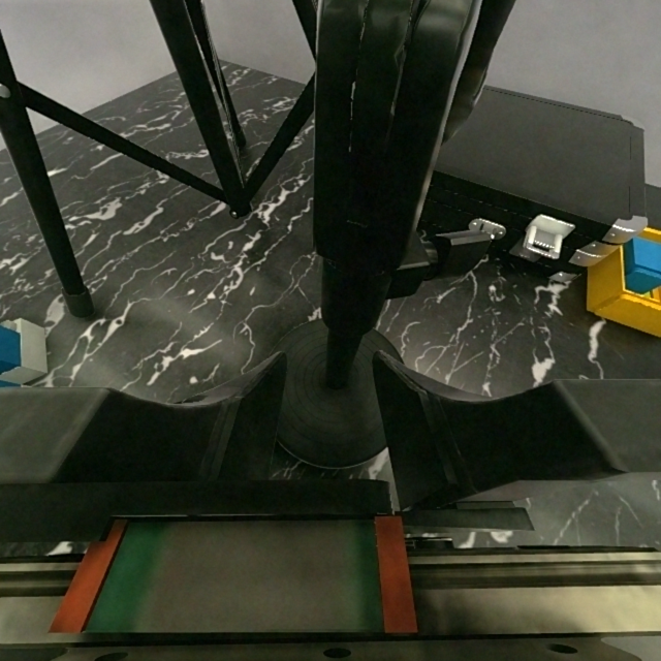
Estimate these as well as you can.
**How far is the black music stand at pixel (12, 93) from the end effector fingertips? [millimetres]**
206 millimetres, roughly.

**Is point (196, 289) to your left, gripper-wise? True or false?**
True

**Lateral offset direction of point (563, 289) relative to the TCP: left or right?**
I'd say right.

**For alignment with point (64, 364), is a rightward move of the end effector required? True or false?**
False

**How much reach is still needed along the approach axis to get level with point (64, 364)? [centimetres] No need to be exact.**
Estimated 3 centimetres.

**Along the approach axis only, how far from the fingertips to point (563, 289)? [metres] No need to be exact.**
Around 0.10 metres forward.

